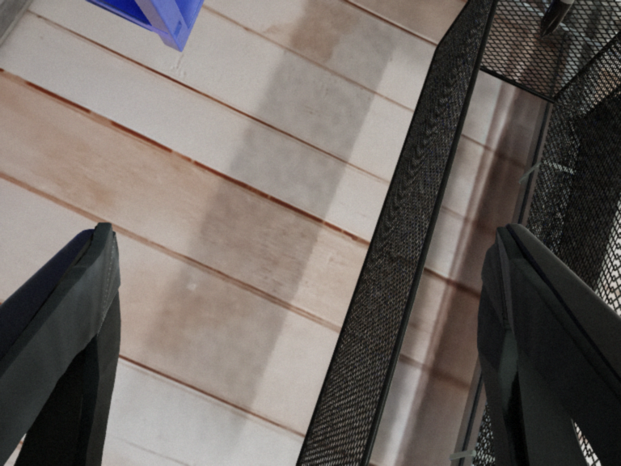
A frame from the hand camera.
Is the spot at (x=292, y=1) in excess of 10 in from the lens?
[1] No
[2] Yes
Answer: [2]
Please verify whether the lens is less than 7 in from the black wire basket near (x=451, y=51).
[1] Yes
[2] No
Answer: [2]
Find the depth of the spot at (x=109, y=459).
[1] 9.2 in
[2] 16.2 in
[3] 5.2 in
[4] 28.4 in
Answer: [2]
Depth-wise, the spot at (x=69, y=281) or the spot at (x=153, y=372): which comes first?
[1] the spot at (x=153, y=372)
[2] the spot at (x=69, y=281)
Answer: [2]
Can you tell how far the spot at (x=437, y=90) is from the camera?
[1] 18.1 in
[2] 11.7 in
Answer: [1]
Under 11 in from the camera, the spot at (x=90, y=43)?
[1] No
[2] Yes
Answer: [1]
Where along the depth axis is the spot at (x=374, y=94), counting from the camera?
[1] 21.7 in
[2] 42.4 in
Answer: [1]
